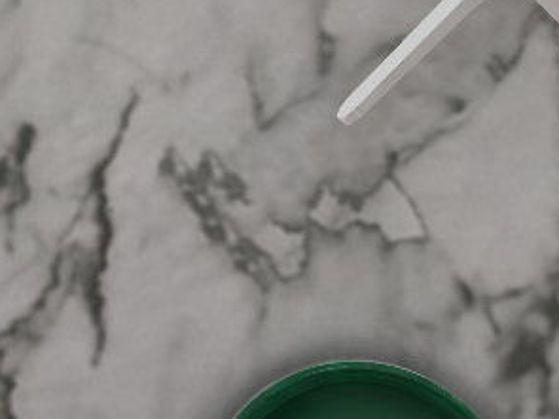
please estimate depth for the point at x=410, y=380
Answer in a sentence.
The point at x=410, y=380 sits about 23 cm away.
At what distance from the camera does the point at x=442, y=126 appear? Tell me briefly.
Roughly 25 cm from the viewpoint.
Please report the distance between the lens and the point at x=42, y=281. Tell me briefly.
24 cm or so.
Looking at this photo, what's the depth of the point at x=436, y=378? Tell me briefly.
About 24 cm.
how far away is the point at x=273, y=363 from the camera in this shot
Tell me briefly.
24 cm.
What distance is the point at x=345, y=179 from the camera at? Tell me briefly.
About 24 cm from the camera.
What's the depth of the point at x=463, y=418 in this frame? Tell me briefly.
Maybe 23 cm.
